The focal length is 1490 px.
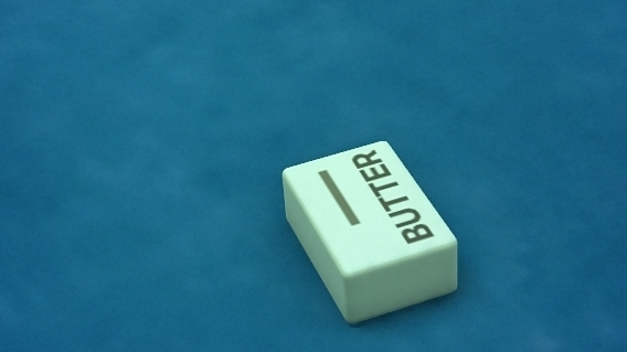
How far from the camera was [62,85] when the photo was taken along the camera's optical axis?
0.391 m

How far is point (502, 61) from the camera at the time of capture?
0.388 m

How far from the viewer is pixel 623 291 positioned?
0.318 m

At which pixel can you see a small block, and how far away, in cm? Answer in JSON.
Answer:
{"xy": [367, 245], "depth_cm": 31.1}

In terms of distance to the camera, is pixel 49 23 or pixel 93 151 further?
pixel 49 23

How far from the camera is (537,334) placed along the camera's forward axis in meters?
0.310

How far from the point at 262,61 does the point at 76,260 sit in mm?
86

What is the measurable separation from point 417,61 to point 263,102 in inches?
1.69

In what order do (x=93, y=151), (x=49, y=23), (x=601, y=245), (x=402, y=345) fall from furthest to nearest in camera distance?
1. (x=49, y=23)
2. (x=93, y=151)
3. (x=601, y=245)
4. (x=402, y=345)

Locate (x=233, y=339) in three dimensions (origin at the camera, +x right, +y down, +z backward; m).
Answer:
(-0.017, 0.034, -0.314)

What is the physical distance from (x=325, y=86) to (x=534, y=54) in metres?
0.056

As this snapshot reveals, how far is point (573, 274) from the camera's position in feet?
1.061

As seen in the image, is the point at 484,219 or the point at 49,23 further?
the point at 49,23

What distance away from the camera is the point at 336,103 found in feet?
1.239

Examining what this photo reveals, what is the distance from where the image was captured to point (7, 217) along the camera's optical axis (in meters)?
0.350

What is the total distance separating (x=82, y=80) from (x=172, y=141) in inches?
1.52

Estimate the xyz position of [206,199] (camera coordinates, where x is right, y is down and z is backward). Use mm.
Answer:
(-25, 5, -351)

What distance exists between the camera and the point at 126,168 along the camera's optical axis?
36.2cm
